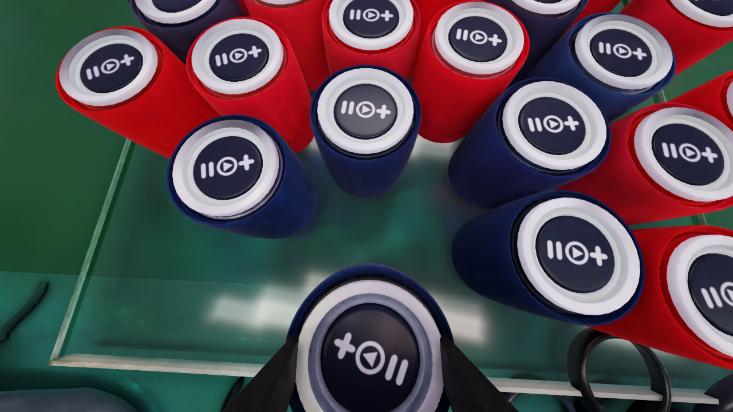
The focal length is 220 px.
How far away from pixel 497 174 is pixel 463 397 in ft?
0.490

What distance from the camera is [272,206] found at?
0.487ft

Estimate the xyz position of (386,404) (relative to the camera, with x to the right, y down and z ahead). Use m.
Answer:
(0.009, 0.091, 0.099)

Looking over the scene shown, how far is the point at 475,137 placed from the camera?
0.605 feet

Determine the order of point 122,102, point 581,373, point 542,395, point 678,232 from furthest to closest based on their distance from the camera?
point 542,395, point 581,373, point 122,102, point 678,232

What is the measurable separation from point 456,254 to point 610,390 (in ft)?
0.586

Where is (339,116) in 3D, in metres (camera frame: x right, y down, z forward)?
(-0.020, -0.066, 0.159)

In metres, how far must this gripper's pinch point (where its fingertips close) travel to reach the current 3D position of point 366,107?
0.151

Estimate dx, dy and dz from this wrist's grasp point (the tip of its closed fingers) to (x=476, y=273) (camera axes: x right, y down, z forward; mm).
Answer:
(90, -14, 69)

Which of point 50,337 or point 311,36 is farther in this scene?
point 50,337

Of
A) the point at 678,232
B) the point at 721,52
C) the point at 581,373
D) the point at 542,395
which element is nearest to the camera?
the point at 678,232

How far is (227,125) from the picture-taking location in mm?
155

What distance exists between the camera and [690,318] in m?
0.124

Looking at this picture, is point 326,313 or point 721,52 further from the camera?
point 721,52

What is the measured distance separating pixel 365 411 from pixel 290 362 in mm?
42

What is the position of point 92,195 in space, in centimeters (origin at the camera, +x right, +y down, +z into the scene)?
(-34.1, -1.3, 27.0)

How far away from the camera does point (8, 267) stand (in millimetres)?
250

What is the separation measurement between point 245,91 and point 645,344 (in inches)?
13.58

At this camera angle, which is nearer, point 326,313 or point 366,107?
point 326,313

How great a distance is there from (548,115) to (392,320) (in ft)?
0.589

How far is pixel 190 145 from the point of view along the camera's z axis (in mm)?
151

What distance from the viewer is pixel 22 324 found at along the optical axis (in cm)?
23.8

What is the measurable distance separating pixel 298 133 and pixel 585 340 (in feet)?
1.114

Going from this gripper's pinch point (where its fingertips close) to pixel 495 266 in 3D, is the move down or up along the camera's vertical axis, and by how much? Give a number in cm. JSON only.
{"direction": "up", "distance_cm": 2.7}

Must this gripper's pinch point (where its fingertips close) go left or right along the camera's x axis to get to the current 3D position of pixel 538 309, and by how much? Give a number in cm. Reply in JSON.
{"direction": "right", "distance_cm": 10.6}

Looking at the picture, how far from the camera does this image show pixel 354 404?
9.9 centimetres

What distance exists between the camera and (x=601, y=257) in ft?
0.440
